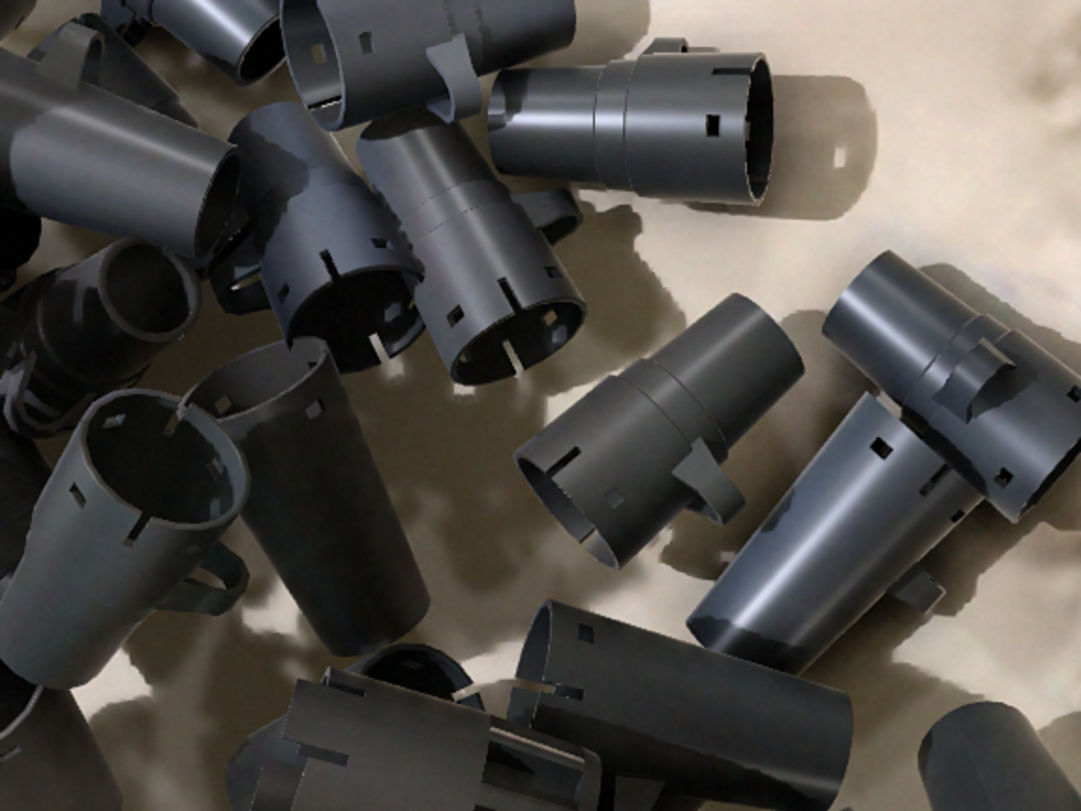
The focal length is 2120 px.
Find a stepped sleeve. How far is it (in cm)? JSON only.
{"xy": [558, 130], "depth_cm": 34.8}
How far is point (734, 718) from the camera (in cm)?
30.8
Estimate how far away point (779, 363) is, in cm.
33.9
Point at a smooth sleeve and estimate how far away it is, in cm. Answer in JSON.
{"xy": [851, 511], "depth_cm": 33.3}
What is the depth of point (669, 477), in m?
0.33
